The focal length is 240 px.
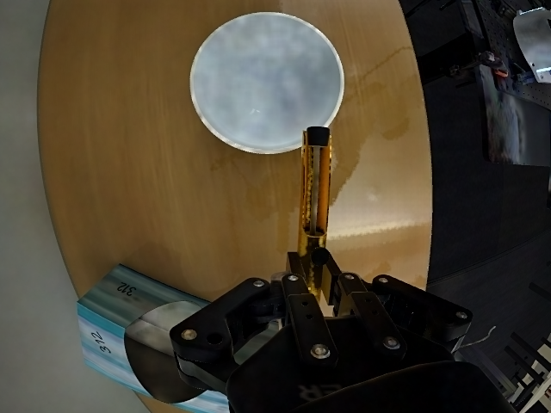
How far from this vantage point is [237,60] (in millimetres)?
210

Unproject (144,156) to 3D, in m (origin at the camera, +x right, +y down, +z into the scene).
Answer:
(-0.151, -0.058, 0.249)

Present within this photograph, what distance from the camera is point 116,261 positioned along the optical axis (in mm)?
274

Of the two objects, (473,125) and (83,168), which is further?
(473,125)

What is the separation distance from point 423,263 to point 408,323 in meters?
0.24

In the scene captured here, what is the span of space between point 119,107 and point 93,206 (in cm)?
13.0

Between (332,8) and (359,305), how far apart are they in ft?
1.02

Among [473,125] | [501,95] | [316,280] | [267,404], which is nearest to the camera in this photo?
[267,404]

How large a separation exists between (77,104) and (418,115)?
0.44m

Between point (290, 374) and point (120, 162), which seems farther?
point (120, 162)

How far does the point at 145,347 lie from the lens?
0.28 metres

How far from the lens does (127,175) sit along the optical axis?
253 mm

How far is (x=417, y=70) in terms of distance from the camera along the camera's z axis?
23.9 centimetres

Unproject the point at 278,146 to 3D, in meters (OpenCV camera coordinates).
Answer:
(0.002, -0.049, 0.194)

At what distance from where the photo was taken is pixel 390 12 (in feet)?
0.72

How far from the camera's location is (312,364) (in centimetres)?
6.2

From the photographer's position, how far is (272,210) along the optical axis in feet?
0.88

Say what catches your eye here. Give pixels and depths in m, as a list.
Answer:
- striped cardboard box (127, 366): 0.197 m
- gold desoldering pump (314, 238): 0.147 m
- bowl (269, 106): 0.237 m
